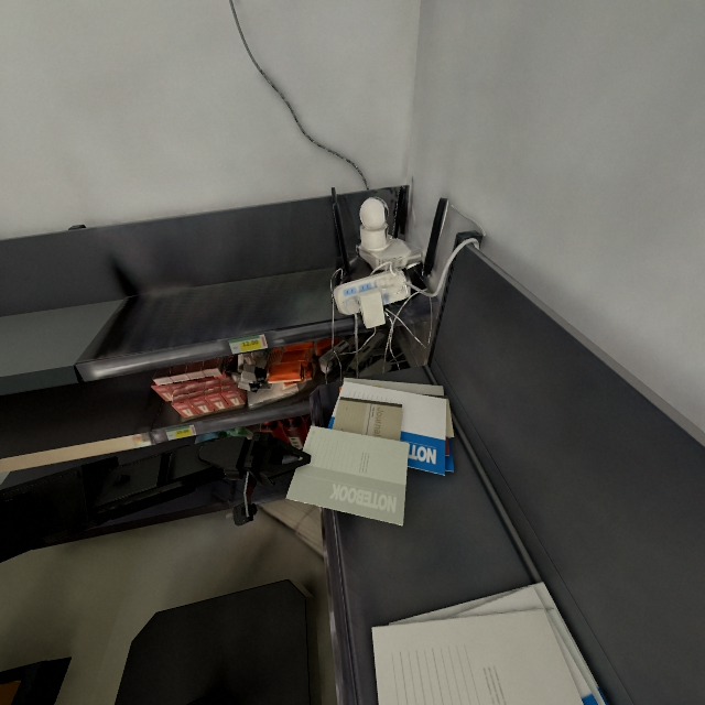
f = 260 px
Prompt: Could you check if the pale grey notebook seen at x=333, y=468 is closer to the camera than 300 mm? Return a boolean.
Response: false

Prompt: How far off is the blue white notebook seen at x=431, y=440 from whoever took this picture in mm?
Response: roughly 538 mm

Prompt: Please estimate how far the blue white notebook seen at x=431, y=440 lies from the orange box seen at x=279, y=373. Use mm.
Response: roughly 520 mm

Prompt: Determine whether the red box seen at x=235, y=398 or pixel x=425, y=495 is closer to the camera.
Response: pixel x=425, y=495

Prompt: is the camera less than 530 mm away from the orange box seen at x=279, y=373
Return a boolean.
Response: false

Prompt: Camera-to-pixel x=368, y=38 range in mm?
Response: roughly 576 mm

Prompt: pixel x=68, y=270 vs pixel x=248, y=480, which is further away
Response: pixel x=68, y=270

